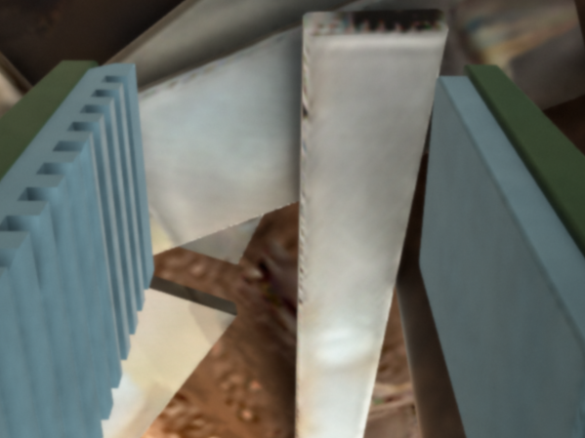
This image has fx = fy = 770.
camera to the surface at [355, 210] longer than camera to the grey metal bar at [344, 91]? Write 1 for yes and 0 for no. 1
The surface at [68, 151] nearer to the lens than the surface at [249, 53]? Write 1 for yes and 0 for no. 1
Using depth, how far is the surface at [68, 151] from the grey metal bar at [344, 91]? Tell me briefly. I get 61 mm.
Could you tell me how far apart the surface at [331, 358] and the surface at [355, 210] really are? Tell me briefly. About 58 mm apart.
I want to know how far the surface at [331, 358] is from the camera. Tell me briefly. Maybe 182 mm.
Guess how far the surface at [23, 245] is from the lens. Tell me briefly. That's 46 mm.
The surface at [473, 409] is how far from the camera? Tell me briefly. Roughly 61 mm from the viewpoint.
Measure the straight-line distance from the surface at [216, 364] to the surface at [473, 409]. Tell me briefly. Roughly 204 mm.
